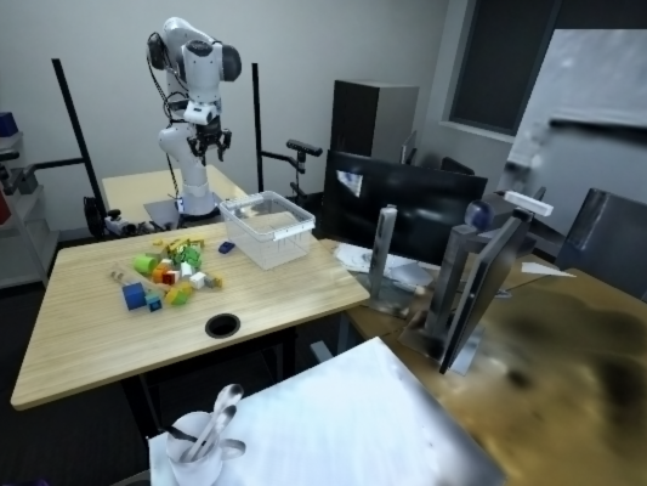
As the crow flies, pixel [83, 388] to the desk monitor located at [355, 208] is 92.9 cm.
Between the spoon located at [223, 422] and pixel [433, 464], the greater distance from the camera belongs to pixel [433, 464].
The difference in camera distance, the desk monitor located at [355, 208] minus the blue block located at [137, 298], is 29.2 cm.
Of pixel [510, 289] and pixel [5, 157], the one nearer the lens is pixel [5, 157].
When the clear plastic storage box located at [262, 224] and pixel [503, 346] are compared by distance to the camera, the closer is pixel [503, 346].
